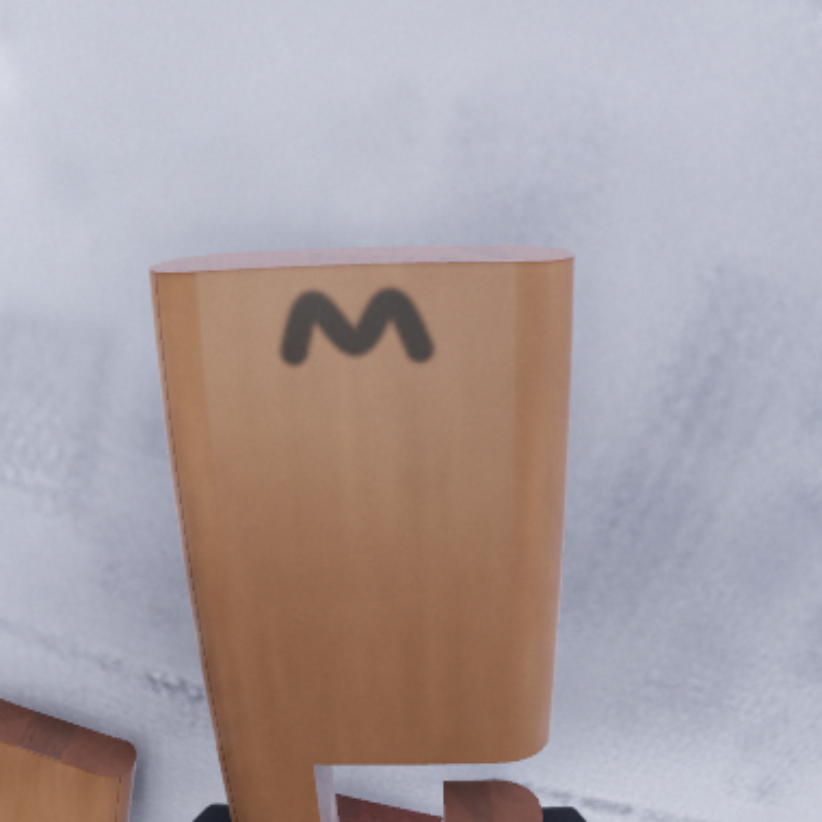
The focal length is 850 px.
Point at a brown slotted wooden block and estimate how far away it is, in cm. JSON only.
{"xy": [442, 403], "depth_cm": 5.4}
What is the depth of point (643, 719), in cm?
12.0
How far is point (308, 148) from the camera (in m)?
0.091
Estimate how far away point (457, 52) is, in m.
0.087
